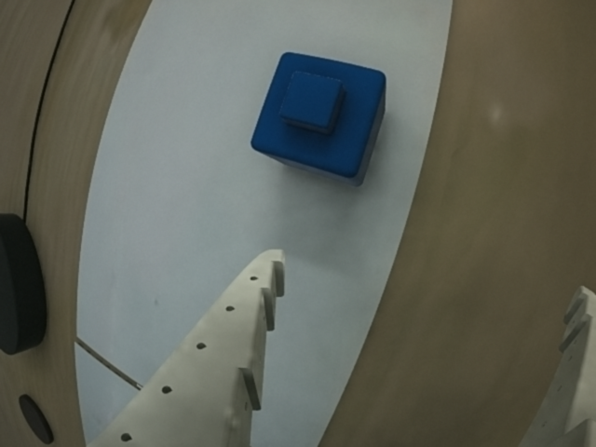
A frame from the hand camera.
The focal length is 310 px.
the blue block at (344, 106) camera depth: 0.10 metres
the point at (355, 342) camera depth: 0.15 metres
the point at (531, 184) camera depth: 0.12 metres
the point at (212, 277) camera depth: 0.17 metres
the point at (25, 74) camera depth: 0.23 metres
